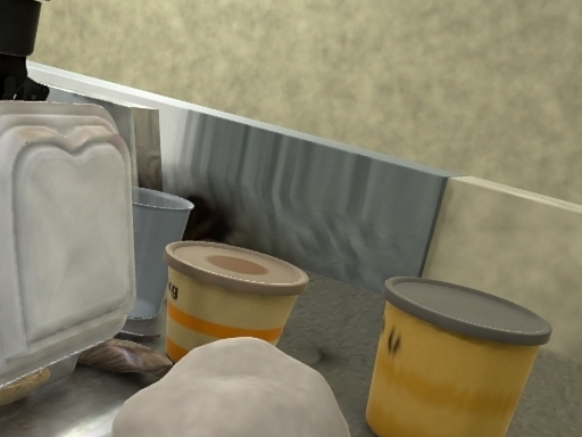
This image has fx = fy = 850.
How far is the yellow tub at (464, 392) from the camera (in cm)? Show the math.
True span: about 12.8 cm
Opposite edges: (376, 353), (520, 395)
Span in the image = sqrt((520 - 376)^2 + (395 - 353)^2) = 150 px
Distance = focal length * true span / span in the image = 850 * 12.8 / 150 = 72.5 cm
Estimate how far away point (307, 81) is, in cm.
226.7
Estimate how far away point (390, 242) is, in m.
1.292
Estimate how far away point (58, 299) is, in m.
0.600
